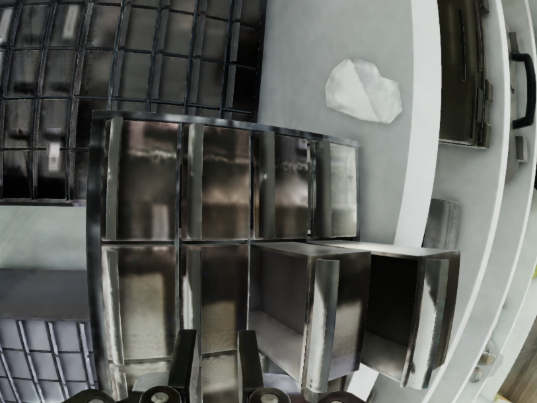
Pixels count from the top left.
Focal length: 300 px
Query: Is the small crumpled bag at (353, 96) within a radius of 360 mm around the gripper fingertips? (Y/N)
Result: Y
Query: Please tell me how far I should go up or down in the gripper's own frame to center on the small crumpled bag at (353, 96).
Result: up 132 mm
